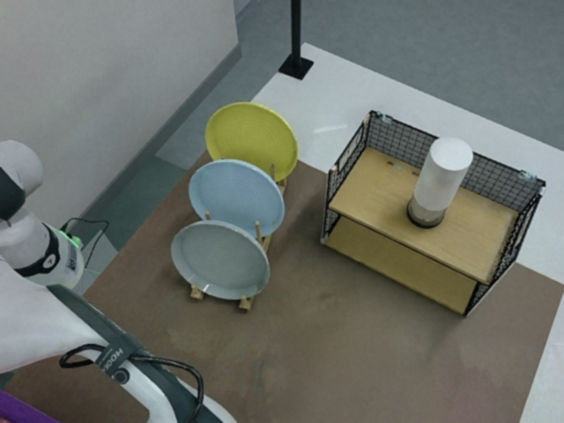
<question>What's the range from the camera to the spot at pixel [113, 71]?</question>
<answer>168.9 centimeters.</answer>
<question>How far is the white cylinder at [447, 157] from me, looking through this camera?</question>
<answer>71.3 centimeters.</answer>
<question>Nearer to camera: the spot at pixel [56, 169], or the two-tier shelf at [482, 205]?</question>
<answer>The two-tier shelf at [482, 205].</answer>
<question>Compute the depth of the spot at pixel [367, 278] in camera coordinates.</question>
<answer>98.1 centimeters.</answer>
